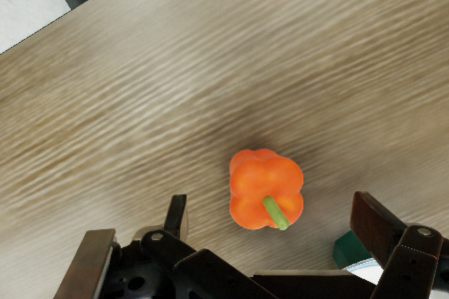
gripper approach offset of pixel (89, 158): 6.1 centimetres
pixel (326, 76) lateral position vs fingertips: Right: 4.9 centimetres
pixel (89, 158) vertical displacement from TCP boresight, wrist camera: Up: 0.5 centimetres
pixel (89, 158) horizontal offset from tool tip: Left: 12.2 centimetres
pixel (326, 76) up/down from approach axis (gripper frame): Up: 6.4 centimetres
